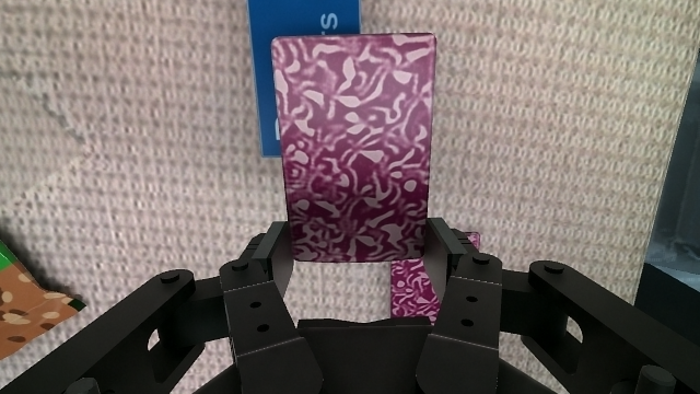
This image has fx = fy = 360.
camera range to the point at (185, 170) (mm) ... 226
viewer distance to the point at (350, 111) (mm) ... 129
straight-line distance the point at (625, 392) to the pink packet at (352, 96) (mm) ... 106
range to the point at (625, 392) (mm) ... 71
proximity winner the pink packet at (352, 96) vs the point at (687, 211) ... pink packet at (352, 96)
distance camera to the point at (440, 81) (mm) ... 211
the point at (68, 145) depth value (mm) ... 222
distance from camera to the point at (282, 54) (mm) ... 124
